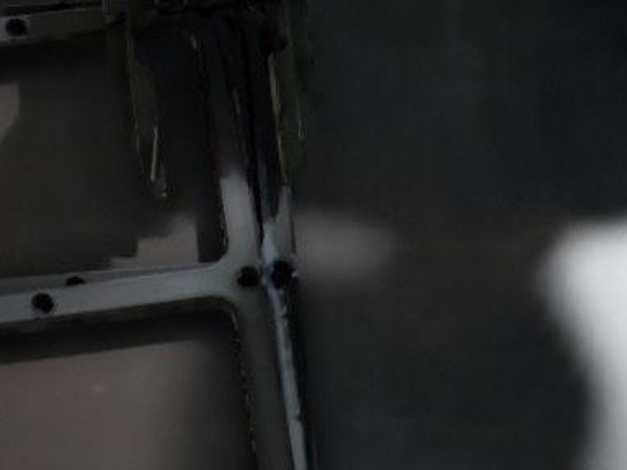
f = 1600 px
how far away is the point at column 43, row 297 from the camera in this shot -> 622 mm
distance from the point at column 244, row 211 to the point at column 249, row 325? -> 48 mm
Estimate the distance from the camera to the point at column 51, row 274. -> 634 mm
Need depth of the point at column 271, row 288 from the camera. -> 634 mm
What distance is the point at column 129, row 48 from the camera at? -> 610 mm
